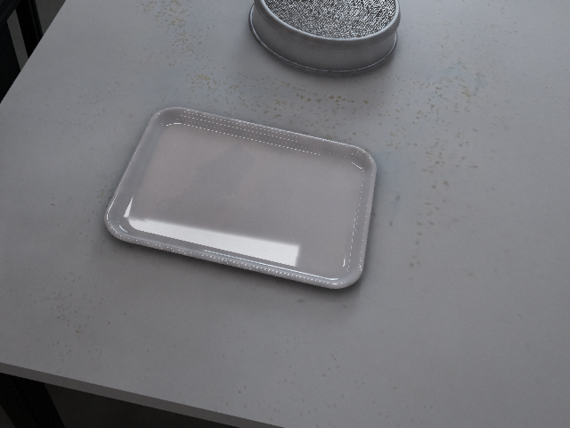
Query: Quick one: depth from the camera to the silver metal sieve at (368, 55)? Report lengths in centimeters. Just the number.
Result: 79.8
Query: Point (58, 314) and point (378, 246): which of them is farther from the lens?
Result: point (378, 246)
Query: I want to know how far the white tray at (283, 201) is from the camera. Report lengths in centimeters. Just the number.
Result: 65.9
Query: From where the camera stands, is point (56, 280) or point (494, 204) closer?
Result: point (56, 280)
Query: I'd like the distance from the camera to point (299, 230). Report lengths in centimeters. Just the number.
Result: 63.8
